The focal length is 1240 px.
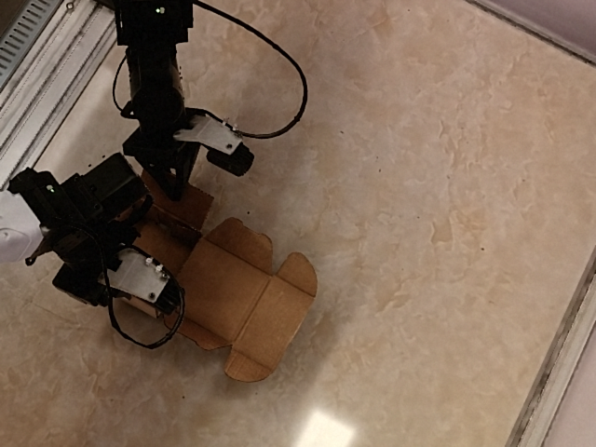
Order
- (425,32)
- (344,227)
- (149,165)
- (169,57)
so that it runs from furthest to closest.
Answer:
(425,32) → (344,227) → (149,165) → (169,57)

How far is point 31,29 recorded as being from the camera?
5.496ft

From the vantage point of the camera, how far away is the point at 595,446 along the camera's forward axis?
134.8 centimetres

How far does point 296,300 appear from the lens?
5.033 feet

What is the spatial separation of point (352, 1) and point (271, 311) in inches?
19.20

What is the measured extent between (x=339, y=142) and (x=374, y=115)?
0.065 m

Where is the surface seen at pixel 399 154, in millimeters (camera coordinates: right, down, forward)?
(137, -94, 1680)

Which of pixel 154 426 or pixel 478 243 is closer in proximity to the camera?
pixel 154 426

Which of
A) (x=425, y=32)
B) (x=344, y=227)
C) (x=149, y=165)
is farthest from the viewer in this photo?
(x=425, y=32)

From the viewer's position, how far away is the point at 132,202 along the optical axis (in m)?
1.372

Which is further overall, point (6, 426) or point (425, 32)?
point (425, 32)

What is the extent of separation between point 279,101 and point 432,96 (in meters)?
0.212

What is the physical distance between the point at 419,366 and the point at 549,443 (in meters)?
0.189

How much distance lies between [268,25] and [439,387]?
1.801 feet

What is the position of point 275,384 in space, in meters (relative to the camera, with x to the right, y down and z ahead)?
(-0.029, 0.202, 1.559)

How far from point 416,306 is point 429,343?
1.98 inches

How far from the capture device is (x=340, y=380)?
5.152 feet

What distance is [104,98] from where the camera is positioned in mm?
1659

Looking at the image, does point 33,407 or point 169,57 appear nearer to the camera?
point 169,57

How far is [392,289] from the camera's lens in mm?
1617

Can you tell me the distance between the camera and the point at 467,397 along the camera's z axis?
158.2 cm

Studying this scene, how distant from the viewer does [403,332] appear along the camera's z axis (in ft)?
5.248

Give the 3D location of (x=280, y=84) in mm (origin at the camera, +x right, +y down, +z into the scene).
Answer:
(-23, -190, 1694)
